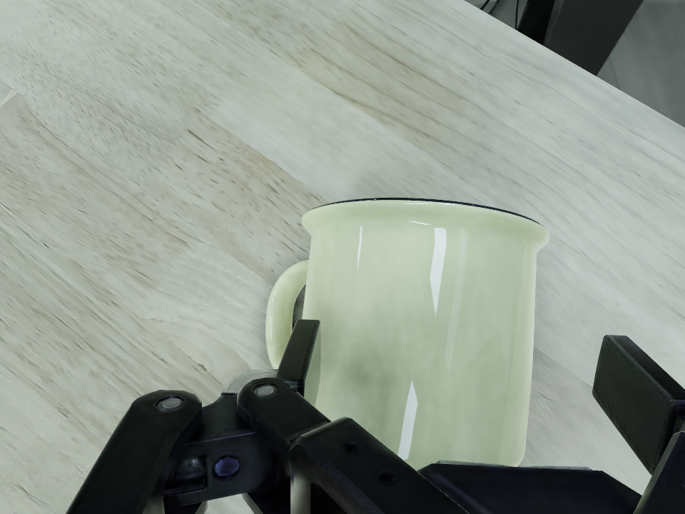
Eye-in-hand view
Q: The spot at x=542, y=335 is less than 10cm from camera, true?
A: nope
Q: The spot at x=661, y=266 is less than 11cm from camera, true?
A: nope
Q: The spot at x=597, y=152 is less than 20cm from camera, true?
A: nope
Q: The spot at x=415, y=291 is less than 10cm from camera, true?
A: nope
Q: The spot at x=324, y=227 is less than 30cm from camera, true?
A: yep
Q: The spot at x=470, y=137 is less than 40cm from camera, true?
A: yep
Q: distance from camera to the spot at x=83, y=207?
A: 27.7cm
